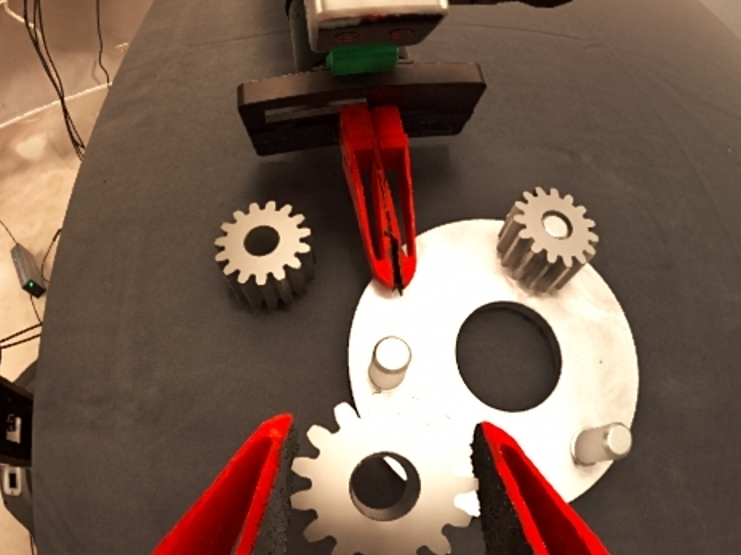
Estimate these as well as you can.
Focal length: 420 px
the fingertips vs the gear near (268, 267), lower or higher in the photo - lower
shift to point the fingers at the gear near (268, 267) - 2 inches to the left, then 1 inch up
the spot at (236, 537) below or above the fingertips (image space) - below
